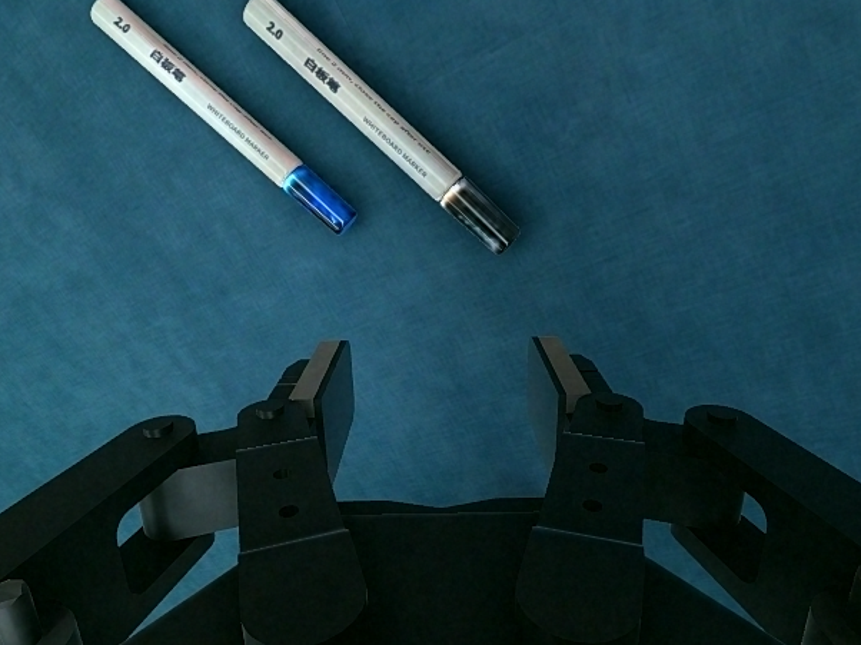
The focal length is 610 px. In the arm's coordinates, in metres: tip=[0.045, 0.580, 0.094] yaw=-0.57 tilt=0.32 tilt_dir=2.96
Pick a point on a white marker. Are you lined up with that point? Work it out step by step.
White marker: at (281, 39)
Where the gripper would land: (526, 230)
Error right in the picture ≈ -0.098 m
Error up in the picture ≈ 0.076 m
Picture right, in the arm's axes = (cos(yaw), sin(yaw)) = (cos(-0.57), sin(-0.57)) = (0.842, -0.540)
Picture up, in the arm's axes = (-sin(yaw), cos(yaw)) = (0.540, 0.842)
Move = error right × picture right + error up × picture up = -0.098 × (0.842, -0.540) + 0.076 × (0.540, 0.842) = (-0.041, 0.117) m
Target = tip + move = (0.045, 0.580) + (-0.041, 0.117) = (0.004, 0.697) m
Length of the move = √((-0.041)² + 0.117²) = 0.124 m
Lined up (within 0.02 m)? 0.124 ≥ 0.02, so no
